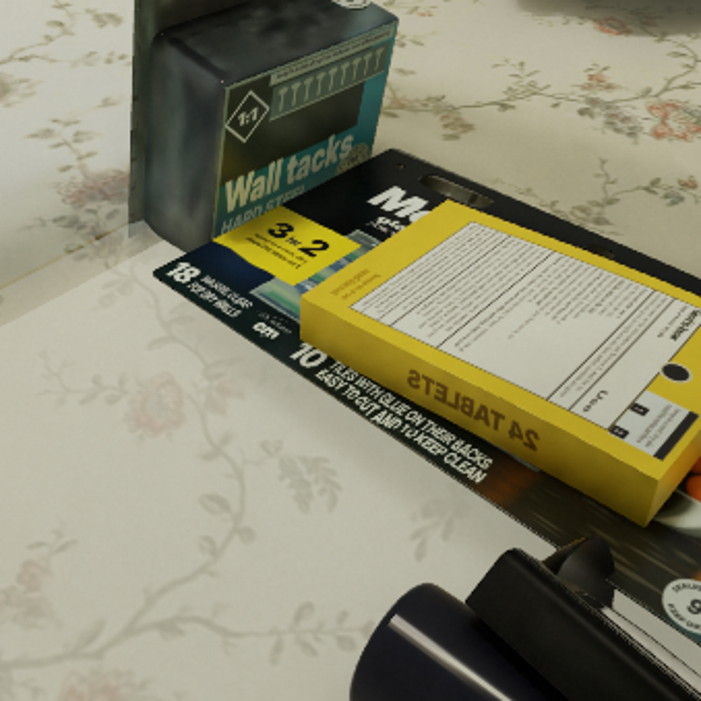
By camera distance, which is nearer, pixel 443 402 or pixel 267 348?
pixel 443 402

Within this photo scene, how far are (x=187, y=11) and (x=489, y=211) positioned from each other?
133mm

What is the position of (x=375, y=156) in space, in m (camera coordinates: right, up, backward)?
(0.010, 0.080, -0.399)

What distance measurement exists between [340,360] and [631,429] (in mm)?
84

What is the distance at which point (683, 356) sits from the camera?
281 mm

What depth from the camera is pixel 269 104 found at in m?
0.331

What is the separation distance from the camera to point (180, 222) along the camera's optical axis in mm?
363

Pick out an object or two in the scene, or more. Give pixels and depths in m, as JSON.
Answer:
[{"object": "dark package", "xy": [309, 81], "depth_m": 0.339}, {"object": "flat yellow box", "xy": [602, 356], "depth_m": 0.278}]

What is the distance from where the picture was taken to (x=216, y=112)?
12.46 inches

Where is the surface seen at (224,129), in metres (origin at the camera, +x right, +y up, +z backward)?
(-0.042, 0.075, -0.321)

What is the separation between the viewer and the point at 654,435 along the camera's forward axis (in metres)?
0.256

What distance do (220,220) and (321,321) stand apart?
0.265 ft

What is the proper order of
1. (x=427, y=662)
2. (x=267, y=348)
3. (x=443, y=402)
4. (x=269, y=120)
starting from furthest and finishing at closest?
(x=269, y=120) → (x=267, y=348) → (x=443, y=402) → (x=427, y=662)

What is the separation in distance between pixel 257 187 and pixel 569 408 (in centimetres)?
15.1

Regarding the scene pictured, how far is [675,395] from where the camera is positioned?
0.268m

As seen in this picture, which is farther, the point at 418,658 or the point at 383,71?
the point at 383,71

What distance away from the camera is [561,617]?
20.6 centimetres

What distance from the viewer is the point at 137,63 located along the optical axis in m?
0.322
